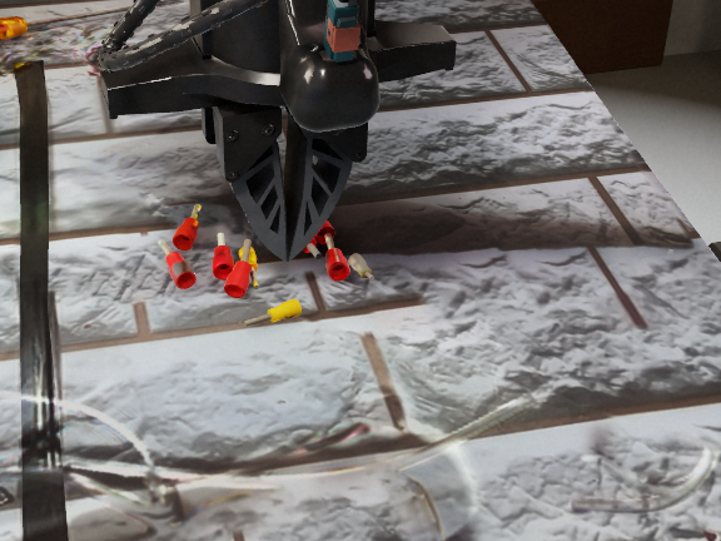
[request] How far from the camera would you say point 59,69 is, in cm? Round it. Leave out the unit.
[reply] 80
[request] I need the actual distance from the red ferrule at 336,259 to point 406,492, not the on-screen one. (Unit: cm) Round it. Leave out the unit.
[reply] 15
[request] Which has more distance from the camera: the red ferrule at 336,259 or the orange screwdriver at 4,30?
[reply] orange screwdriver
[request] i need the depth for the yellow ferrule at 294,308
(Unit: cm) Round it. Leave out the unit.
[reply] 60
[request] Quick one: how much further out is point 443,268 than point 406,492, in cm? Round it. Leave out the unit.
[reply] 12
[request] Along the viewing direction, how far away is point 74,108, in cm? Round it. Leave out the unit.
[reply] 76
[request] How far is it from the yellow ferrule at 294,308 over to the orange screwdriver at 4,30, in cm? Round it. Leave out the unit.
[reply] 33
